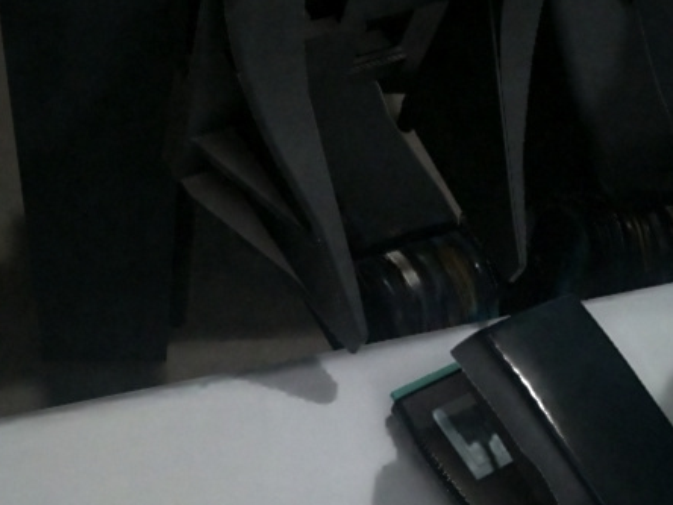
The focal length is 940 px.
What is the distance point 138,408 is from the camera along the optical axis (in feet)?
0.911

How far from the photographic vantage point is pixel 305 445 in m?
0.279

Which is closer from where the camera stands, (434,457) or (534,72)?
(434,457)

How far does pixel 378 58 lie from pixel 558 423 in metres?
0.154

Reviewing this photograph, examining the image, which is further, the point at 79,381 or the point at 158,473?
the point at 79,381

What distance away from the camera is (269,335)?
1.192 meters

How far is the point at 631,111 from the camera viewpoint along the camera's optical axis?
70.6 centimetres

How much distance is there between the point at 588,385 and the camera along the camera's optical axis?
23.5 cm

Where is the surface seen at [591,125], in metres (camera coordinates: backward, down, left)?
(-0.692, -0.095, -0.190)

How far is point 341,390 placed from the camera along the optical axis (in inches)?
11.54

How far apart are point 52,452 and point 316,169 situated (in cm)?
10.8

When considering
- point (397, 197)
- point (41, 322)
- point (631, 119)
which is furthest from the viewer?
point (41, 322)

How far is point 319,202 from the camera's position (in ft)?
0.853

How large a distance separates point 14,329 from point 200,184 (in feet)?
2.989

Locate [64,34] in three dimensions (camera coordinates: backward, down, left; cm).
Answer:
(-75.4, -17.1, 21.3)

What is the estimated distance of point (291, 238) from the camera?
285mm

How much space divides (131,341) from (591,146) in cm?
62.4

